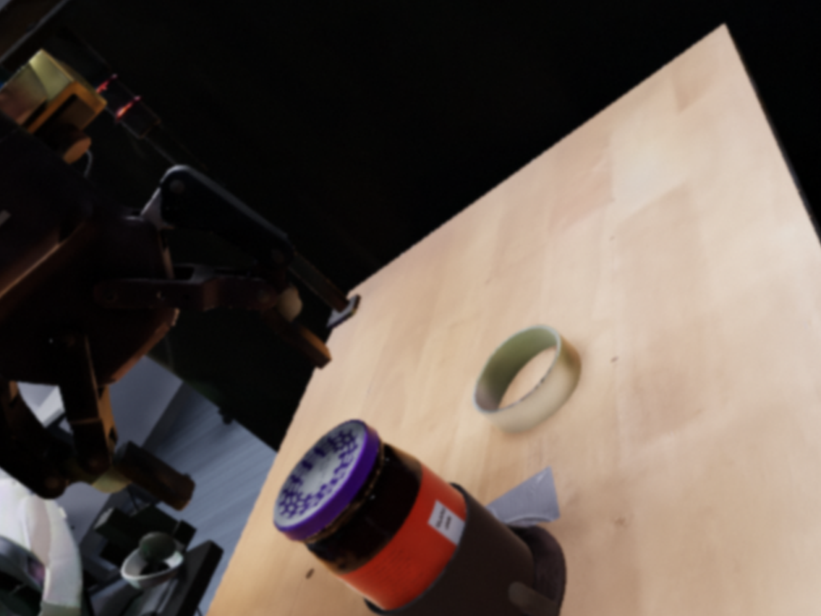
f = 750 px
Q1. The tape roll width? Roughly is fine. Tell me briefly.
A1. About 8 centimetres across.

Q2. Depth reading at the white headset near column 2, row 513? Roughly is fine. Tell me briefly.
A2. About 79 centimetres.

Q3. Between the tape roll and the dark jar near column 391, row 560, which is at greater depth? Tell me briefly.
A3. My answer is the tape roll.

